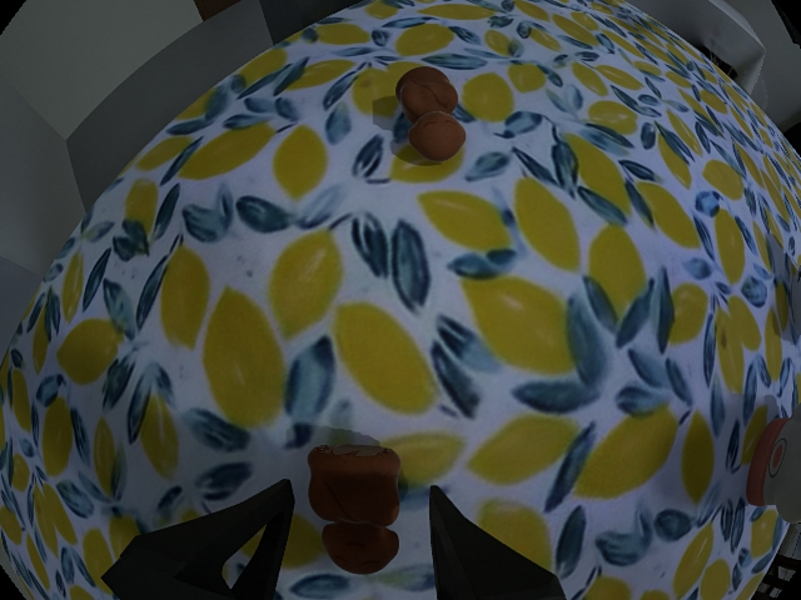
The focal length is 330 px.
1. Would the point at [423, 76] remain out ahead of the end effector after it moves 3 cm forward? Reply YES or NO.
YES
2. Estimate the distance from the camera to the point at [412, 113]. In cm, please.
roughly 17.2 cm
3. how far is the point at [412, 113] off the gripper line vertically in the hand cam
In cm, please.
17.9 cm up
4. How do I reposition the tool tip sideways and up or down so it's aimed at the point at [321, 13] (cm)?
7.4 cm to the left / 37.8 cm up
5. how far left or right do the fingers have to go to be in line with the point at [423, 76]
In cm, please.
3.1 cm to the right
6. Would the point at [321, 13] remain out ahead of the end effector after it moves 11 cm forward? Reply YES or NO.
YES
7. Would a move to the left bring the gripper in line with the point at [412, 113]? Reply YES or NO.
NO
8. In the wrist camera's image, what's the vertical gap between the point at [423, 76] and the gripper's pointing direction (cm)?
20.4 cm up
